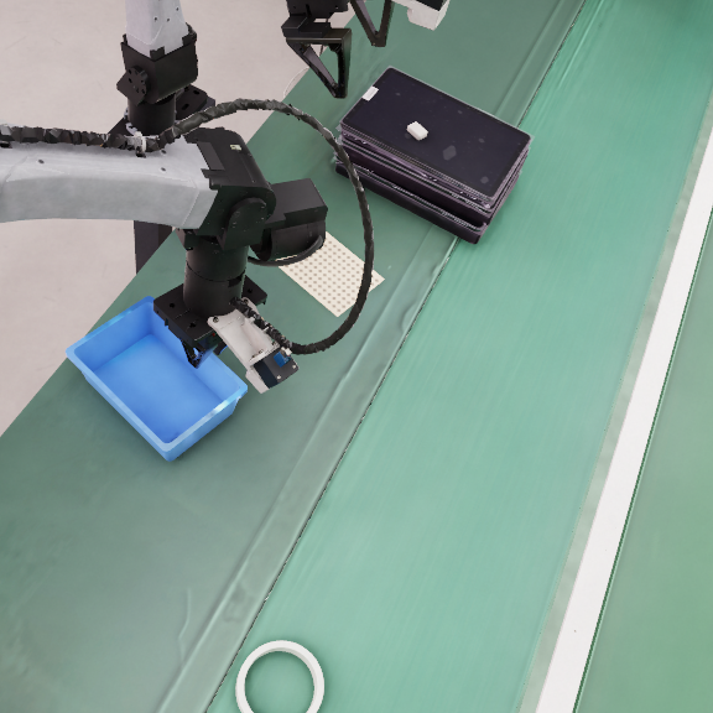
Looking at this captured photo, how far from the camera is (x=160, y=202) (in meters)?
0.603

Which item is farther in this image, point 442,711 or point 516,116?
point 516,116

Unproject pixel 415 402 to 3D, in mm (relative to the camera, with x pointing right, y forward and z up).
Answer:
(74, 970, -59)

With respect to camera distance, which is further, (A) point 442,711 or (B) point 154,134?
(B) point 154,134

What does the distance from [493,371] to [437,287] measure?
5.68 inches

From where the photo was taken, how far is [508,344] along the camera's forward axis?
105.0 cm

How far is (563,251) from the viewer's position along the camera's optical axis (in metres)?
1.164

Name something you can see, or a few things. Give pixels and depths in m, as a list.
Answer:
- tape roll (241, 676): 0.743 m
- small blue box (118, 368): 0.917 m
- black rectangular slab (475, 164): 1.086 m

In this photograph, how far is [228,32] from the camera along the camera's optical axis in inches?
93.99

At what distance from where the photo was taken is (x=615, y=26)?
59.24 inches

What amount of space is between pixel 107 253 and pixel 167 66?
0.995m

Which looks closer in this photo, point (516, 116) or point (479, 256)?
point (479, 256)

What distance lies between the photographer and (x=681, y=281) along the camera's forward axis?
1.181 m

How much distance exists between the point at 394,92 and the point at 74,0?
1.602m

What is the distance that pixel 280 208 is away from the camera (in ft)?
2.325

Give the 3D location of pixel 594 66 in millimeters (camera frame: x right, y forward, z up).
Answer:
(431, 1424, 523)

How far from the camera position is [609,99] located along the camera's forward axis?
1.382m

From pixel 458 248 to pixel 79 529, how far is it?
2.085 feet
